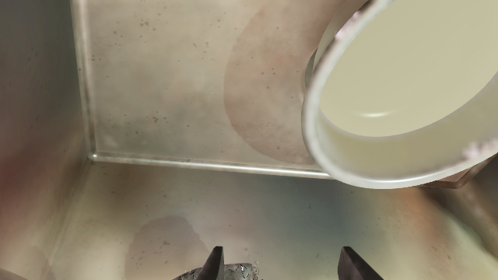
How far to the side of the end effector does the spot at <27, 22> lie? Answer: left 15.5 centimetres
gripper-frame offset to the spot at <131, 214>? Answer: left 14.5 centimetres; down 15.0 centimetres; forward 18.8 centimetres
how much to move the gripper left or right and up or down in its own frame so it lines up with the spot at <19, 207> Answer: left 17.8 centimetres; down 5.5 centimetres
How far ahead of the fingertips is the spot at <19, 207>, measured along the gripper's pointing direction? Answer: 9.1 centimetres
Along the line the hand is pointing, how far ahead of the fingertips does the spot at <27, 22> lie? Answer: 13.0 centimetres
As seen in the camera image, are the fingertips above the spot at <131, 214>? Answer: no
